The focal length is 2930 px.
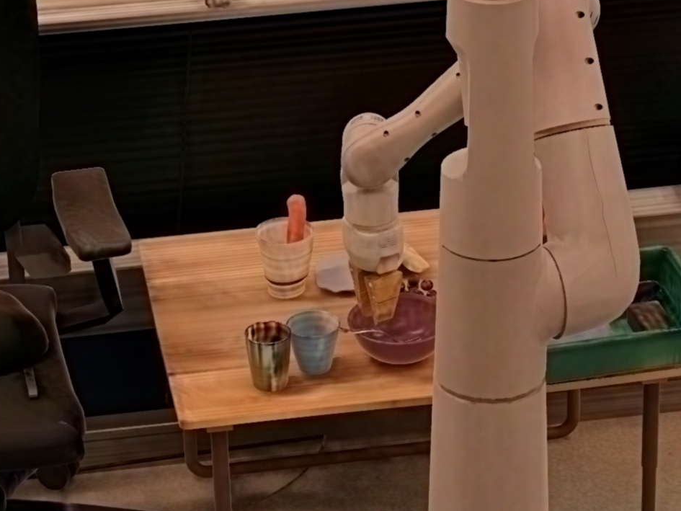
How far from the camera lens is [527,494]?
405.1 centimetres

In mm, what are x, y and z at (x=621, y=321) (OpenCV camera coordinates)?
(437, 103, 4549)

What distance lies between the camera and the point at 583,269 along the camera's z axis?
3.958 metres

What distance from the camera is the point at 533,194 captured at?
12.665ft

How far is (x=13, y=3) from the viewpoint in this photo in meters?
4.632

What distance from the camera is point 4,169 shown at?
4.726 metres

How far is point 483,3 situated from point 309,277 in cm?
108.7

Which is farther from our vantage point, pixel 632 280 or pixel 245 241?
pixel 245 241

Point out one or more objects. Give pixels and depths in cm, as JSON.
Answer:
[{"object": "whitish cup", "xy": [284, 267], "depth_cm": 461.6}, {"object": "brown striped cup", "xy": [273, 357], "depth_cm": 436.6}, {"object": "blue cup", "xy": [308, 346], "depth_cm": 440.3}]

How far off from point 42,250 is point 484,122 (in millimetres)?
1211

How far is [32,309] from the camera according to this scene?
4652 mm

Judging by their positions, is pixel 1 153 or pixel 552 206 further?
pixel 1 153

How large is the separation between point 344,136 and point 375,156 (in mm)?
83

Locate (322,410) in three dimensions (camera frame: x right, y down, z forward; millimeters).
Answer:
(-27, 231, 4362)

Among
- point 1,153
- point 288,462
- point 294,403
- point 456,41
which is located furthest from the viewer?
point 288,462

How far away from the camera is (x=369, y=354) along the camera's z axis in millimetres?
4448

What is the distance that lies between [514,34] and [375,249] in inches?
26.34

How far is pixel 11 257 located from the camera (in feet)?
15.723
